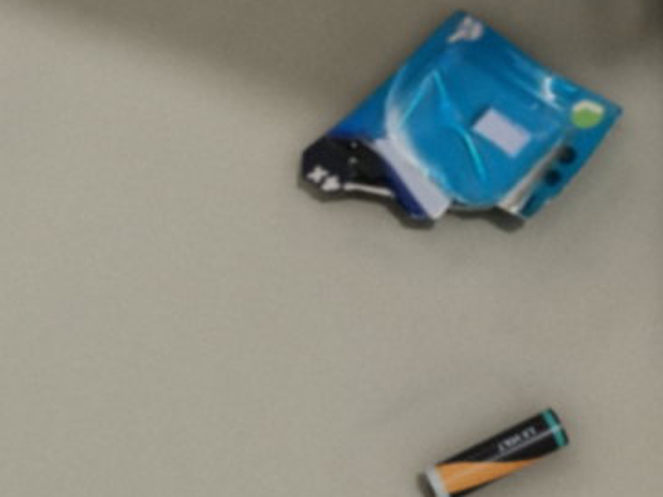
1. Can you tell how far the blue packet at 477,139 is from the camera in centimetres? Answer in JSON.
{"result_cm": 46.0}
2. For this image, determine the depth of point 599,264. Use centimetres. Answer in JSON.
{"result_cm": 45.1}
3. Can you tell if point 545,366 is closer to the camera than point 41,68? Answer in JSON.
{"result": true}
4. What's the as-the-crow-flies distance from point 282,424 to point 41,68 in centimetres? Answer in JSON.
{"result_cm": 18.8}
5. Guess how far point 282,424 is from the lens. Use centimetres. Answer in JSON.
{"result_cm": 44.5}
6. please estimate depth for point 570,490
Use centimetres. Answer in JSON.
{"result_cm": 42.1}
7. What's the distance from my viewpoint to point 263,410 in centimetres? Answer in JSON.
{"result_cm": 44.9}
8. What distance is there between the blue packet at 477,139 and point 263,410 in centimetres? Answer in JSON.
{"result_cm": 12.7}
